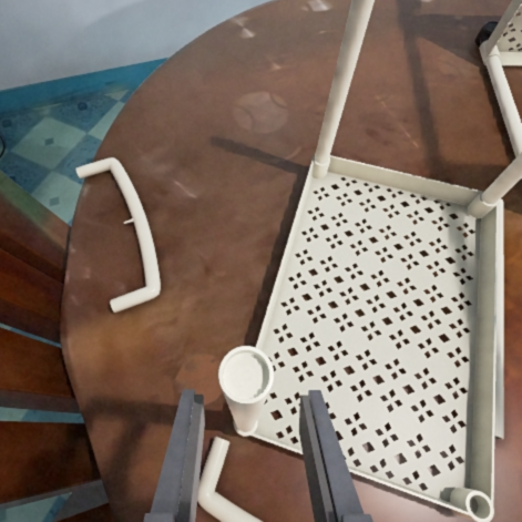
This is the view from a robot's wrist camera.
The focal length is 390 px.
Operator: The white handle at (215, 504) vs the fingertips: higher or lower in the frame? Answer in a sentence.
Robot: In the frame, the white handle at (215, 504) appears lower than the fingertips.
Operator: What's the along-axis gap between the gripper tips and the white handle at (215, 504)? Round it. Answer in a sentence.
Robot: For the fingertips to be even with the white handle at (215, 504), the arm must advance 4 inches.
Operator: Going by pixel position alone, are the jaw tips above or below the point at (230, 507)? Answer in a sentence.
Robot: In the photo, the jaw tips are above the point at (230, 507).
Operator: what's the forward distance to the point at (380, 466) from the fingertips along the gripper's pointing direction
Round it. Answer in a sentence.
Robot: In the pointing direction, the distance still to close between the jaws and the point at (380, 466) is 5 inches.
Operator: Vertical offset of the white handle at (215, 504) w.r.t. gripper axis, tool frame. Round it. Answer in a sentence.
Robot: In tool coordinates, the vertical delta from the gripper's pointing axis to the white handle at (215, 504) is 8 inches down.
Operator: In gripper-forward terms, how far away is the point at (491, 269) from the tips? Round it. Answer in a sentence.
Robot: In the pointing direction, the distance still to close between the jaws and the point at (491, 269) is 9 inches.
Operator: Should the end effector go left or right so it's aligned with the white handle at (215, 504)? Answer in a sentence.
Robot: The side of the gripper that the white handle at (215, 504) is on is the left.
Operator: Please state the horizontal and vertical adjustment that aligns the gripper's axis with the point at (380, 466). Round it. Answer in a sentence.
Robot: Aligning the claw with the point at (380, 466) in the end effector's frame takes 4 inches right and 7 inches down.
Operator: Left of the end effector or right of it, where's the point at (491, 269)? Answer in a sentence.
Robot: Compared with the jaws, the point at (491, 269) is off to the right.
